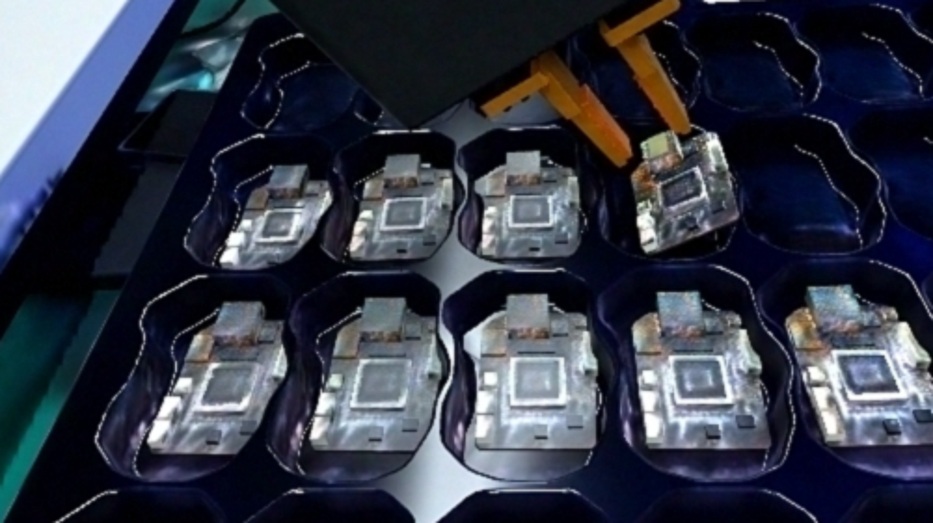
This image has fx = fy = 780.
Q: Jaw opening for the circuit board located at column 671, row 205, in centimetres?
A: 4.0 cm
